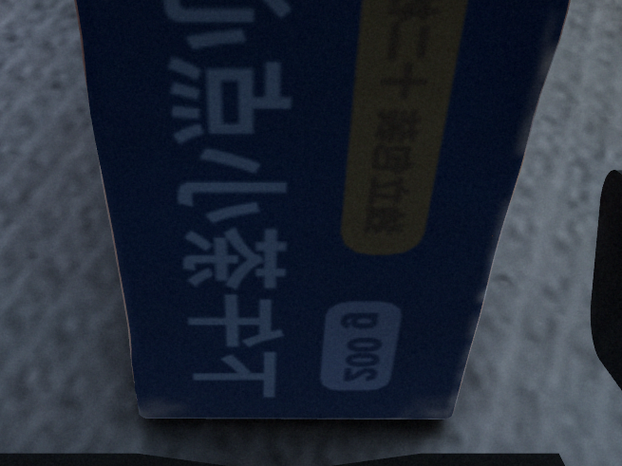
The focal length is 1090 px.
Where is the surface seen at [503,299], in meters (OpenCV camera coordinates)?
(0.033, 0.011, 0.189)

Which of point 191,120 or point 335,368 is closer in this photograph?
point 191,120

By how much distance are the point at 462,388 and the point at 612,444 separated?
0.024 metres

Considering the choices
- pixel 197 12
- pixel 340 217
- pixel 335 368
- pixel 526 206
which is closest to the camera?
pixel 197 12

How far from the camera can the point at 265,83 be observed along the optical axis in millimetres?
111

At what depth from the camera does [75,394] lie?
6.61 inches

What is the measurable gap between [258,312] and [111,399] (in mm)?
38

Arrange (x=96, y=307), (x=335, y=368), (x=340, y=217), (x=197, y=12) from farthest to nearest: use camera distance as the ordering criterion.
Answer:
(x=96, y=307) → (x=335, y=368) → (x=340, y=217) → (x=197, y=12)

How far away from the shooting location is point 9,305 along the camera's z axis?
0.586 ft

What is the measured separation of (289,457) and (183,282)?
0.131 ft

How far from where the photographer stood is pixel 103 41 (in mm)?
106

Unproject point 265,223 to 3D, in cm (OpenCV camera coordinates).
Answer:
(-0.5, -0.1, 12.9)

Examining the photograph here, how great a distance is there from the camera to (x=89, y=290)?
18.2cm

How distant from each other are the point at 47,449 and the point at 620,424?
89 millimetres

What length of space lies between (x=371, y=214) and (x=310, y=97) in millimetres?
21

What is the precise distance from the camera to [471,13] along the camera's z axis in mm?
105

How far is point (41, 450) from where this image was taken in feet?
0.527

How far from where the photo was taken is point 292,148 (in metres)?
0.119

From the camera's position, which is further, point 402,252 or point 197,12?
point 402,252

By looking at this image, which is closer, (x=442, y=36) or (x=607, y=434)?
(x=442, y=36)

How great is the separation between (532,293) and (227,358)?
6.4 centimetres

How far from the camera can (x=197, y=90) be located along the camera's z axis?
0.366 feet

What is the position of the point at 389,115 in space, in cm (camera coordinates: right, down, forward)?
(0.8, -1.3, 11.5)
